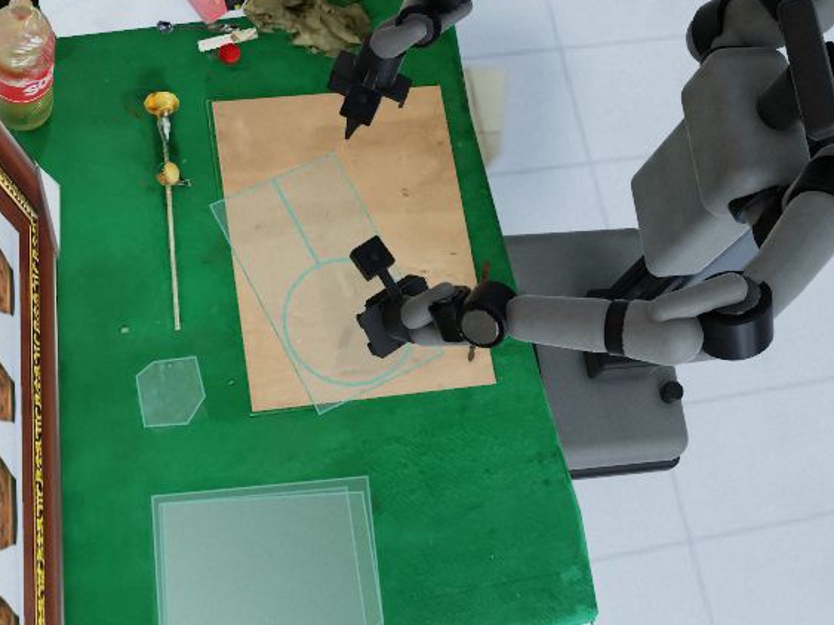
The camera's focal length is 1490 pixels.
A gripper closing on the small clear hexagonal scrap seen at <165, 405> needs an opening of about 0.09 m.
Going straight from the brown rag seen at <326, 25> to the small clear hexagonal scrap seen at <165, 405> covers 0.61 m.
